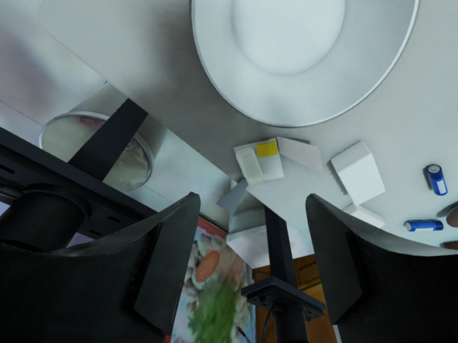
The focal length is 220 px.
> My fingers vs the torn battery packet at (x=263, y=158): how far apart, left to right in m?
0.011 to the right
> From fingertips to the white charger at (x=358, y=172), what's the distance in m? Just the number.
0.144
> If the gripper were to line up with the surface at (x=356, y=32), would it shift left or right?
right
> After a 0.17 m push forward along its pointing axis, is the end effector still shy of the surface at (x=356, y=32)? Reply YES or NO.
NO
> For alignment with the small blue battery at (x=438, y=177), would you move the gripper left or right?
right
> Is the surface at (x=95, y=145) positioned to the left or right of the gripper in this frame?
left
